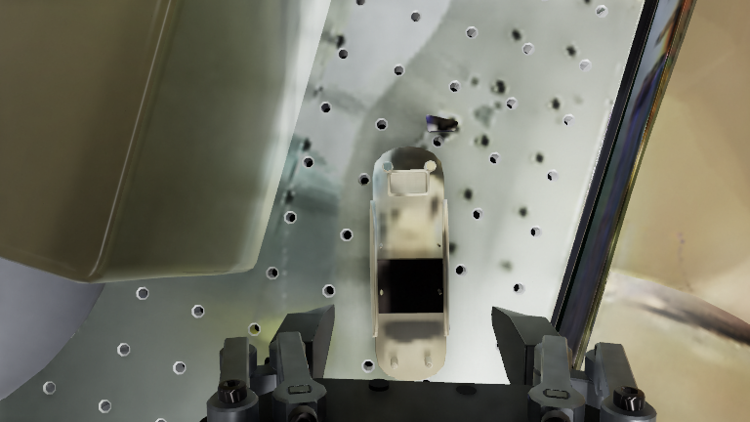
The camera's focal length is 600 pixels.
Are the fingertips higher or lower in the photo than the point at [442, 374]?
higher
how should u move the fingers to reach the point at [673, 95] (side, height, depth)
12.5 cm right, 8.6 cm up and 6.9 cm forward
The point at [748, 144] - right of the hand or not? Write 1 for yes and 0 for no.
1
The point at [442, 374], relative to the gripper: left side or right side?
right
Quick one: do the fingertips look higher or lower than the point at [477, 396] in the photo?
higher
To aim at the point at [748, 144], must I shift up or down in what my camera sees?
up
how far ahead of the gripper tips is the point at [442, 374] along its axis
roughly 1.1 cm
